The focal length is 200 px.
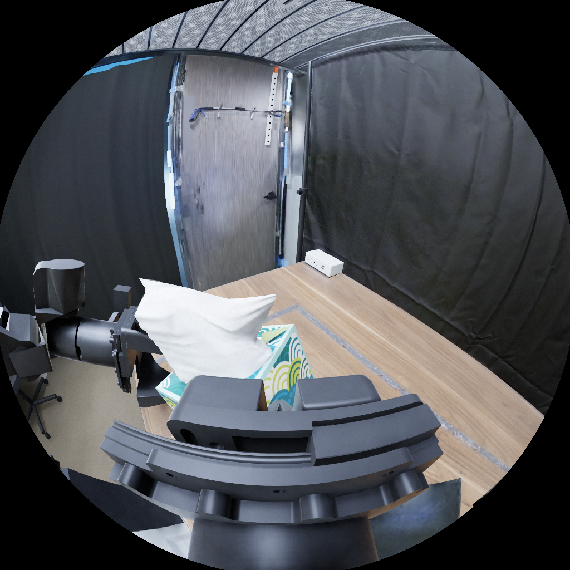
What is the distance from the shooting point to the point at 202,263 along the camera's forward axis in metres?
1.761

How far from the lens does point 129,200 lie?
1.075 meters

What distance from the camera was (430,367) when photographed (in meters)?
0.374

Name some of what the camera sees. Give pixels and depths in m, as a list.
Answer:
- white tissue [203, 344]: 0.122 m
- white power socket box [322, 259]: 0.729 m

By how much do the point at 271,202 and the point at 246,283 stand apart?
58.02 inches

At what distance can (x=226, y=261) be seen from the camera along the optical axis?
6.260 feet

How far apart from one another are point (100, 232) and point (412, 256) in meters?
1.857

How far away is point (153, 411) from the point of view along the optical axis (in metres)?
0.270

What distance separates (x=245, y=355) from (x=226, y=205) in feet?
5.738

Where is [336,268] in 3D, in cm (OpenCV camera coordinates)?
(18.6, -5.9, 70.8)

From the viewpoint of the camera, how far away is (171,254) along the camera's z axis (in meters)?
1.489

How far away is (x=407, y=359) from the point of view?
401mm

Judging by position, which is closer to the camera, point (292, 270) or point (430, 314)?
point (430, 314)

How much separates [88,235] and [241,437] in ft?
5.831

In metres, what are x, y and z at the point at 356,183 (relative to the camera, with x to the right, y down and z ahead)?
(0.231, -0.328, 0.563)

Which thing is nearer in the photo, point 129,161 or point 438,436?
point 438,436

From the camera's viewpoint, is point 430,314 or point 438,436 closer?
point 438,436

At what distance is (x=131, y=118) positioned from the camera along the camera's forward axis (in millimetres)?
753
